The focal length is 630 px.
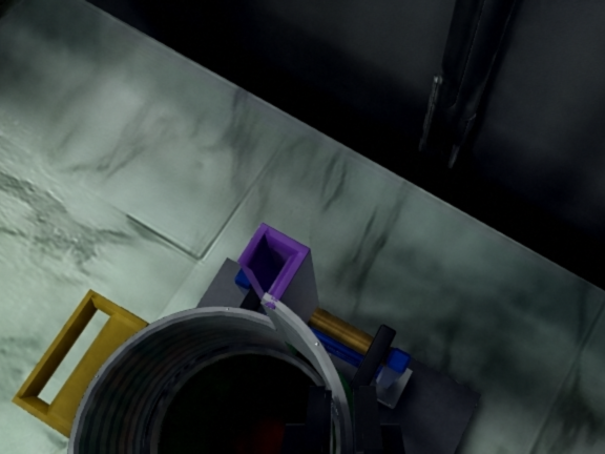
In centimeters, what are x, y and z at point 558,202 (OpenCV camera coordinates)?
(30.3, -2.9, 72.3)

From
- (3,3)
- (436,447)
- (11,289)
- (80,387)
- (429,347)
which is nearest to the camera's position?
(80,387)

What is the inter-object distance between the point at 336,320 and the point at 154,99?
0.325 meters

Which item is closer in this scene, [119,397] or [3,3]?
[119,397]

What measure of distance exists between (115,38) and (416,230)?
1.123ft

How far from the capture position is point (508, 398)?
0.482 meters

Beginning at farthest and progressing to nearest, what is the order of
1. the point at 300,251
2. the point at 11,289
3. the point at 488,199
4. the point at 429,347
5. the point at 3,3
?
the point at 488,199, the point at 3,3, the point at 11,289, the point at 429,347, the point at 300,251

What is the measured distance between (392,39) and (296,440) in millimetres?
529

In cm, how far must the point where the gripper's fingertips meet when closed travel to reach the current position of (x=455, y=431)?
29.5

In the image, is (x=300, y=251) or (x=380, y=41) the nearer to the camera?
(x=300, y=251)

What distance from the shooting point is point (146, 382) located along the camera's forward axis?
31.1 centimetres

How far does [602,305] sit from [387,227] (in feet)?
0.618

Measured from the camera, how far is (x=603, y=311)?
499mm

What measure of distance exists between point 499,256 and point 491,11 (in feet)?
0.650

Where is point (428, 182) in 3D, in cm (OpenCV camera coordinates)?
(16.5, -5.9, 81.2)

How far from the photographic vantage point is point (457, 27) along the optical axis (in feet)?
1.684

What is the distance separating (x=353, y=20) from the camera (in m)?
0.646

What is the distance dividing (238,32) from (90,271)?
0.404 m

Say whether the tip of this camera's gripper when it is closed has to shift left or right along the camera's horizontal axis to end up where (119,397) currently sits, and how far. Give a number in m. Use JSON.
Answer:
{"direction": "left", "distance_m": 0.095}

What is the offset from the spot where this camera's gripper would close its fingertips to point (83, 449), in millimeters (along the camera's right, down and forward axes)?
(-101, 25, 56)

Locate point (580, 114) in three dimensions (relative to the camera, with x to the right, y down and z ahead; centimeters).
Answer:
(25.7, -10.5, 56.4)

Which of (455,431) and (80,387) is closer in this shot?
(80,387)

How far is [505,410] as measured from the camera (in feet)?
1.574

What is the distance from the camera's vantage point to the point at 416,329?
1.655ft

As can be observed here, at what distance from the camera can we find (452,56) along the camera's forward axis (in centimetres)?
55.0

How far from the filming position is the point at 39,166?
0.573 m

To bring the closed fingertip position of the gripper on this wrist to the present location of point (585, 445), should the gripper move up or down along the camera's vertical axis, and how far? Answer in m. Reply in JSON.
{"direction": "down", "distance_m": 0.102}
